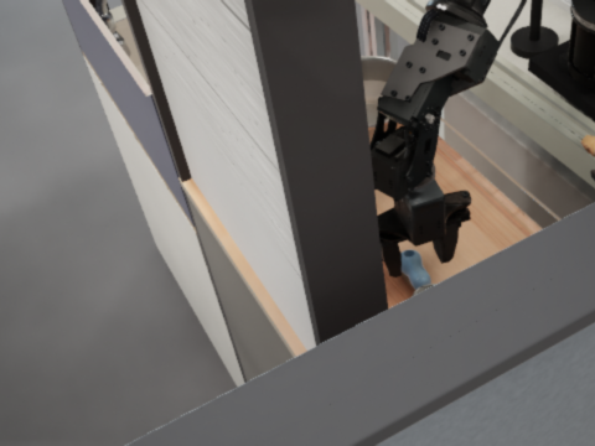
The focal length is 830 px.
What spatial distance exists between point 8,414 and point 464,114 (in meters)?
0.870

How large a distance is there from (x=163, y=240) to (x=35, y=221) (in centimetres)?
40.1

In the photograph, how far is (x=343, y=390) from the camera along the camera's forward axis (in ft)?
1.396

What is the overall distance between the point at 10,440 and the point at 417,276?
861mm

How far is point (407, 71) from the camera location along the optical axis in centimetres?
60.4

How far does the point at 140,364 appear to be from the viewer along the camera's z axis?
4.539ft

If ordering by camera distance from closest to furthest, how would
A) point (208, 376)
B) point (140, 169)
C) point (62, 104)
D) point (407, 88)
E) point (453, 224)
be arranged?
point (407, 88), point (453, 224), point (140, 169), point (208, 376), point (62, 104)

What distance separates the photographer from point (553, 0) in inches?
43.66

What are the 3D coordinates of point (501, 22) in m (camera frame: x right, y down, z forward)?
(0.271, -0.266, 1.101)

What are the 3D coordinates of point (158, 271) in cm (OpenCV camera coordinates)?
(-25.6, 9.0, 152.4)

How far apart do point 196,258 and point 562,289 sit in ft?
2.218

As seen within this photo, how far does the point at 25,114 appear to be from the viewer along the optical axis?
6.319 feet

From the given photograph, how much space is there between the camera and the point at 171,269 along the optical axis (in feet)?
4.896

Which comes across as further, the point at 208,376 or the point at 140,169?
the point at 208,376

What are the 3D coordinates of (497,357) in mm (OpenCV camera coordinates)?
(103, 69, 427)

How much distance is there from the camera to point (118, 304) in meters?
1.483

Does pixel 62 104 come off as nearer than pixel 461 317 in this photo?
No

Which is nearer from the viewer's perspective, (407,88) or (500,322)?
(500,322)

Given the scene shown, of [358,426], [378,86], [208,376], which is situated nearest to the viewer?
[358,426]

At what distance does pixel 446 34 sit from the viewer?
1.944 feet

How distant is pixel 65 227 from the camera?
1.642 meters

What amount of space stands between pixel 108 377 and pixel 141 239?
1.015ft

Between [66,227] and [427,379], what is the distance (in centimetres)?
132.8
